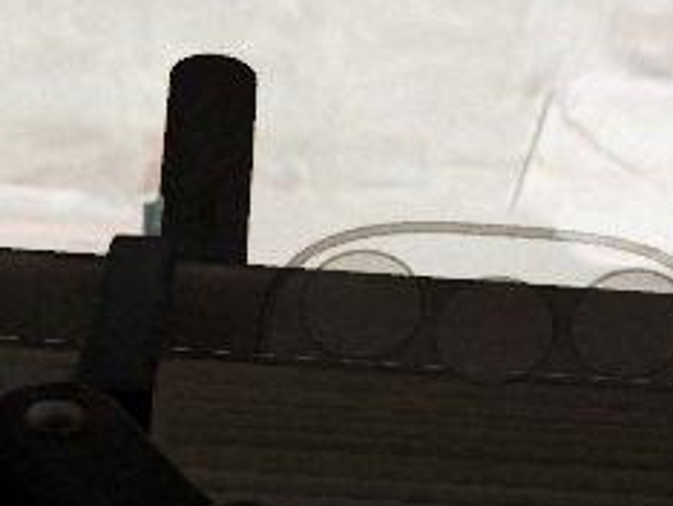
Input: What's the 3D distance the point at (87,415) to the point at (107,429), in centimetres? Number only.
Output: 0.3
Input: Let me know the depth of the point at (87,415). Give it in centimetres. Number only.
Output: 11.7
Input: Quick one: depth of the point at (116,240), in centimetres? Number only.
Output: 15.5
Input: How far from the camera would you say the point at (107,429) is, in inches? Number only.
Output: 4.5
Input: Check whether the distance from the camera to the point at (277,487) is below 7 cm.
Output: no
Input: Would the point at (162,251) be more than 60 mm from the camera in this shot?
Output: yes
